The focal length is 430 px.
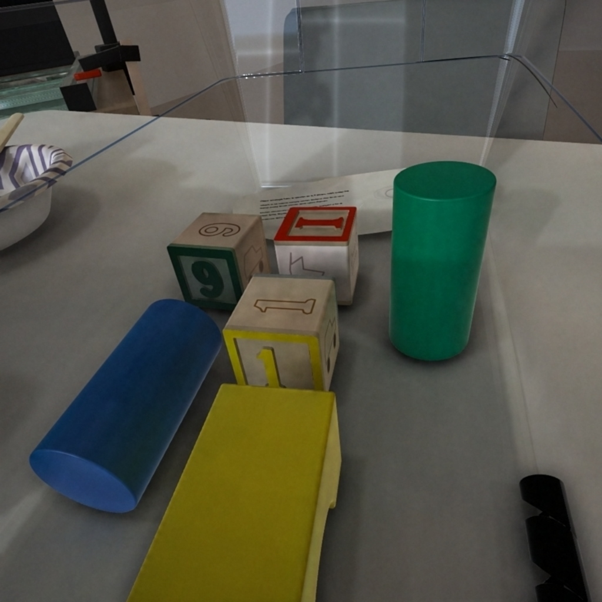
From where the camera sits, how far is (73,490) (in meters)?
0.12

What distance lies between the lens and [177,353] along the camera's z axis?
13.1 centimetres

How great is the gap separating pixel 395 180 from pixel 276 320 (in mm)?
54

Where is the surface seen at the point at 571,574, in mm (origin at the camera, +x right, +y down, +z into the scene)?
(54, 55, 87)

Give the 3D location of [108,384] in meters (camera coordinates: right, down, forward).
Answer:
(-0.052, 0.023, 0.117)

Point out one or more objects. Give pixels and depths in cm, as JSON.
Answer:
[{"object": "wooden number block", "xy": [211, 253], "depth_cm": 17.0}, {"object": "blue block", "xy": [108, 416], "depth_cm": 11.0}, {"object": "yellow block", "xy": [247, 532], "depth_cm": 8.1}, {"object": "green cylinder", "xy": [457, 208], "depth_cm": 11.6}]

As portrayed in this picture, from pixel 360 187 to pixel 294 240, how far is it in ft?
0.34

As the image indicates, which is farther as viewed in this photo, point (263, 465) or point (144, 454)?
point (144, 454)

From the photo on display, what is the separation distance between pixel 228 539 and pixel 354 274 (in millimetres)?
125

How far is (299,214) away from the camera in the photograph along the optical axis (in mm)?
186

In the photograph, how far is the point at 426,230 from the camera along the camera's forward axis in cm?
12.2

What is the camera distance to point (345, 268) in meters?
0.17

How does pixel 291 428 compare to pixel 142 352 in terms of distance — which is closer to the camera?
pixel 291 428

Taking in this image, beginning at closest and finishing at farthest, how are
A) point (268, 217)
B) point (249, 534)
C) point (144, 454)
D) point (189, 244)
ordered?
point (249, 534), point (144, 454), point (189, 244), point (268, 217)

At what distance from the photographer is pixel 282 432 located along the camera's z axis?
97mm

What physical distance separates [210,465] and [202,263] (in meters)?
0.10

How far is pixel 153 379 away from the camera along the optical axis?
12.2cm

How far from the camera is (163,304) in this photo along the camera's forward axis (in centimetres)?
14.4
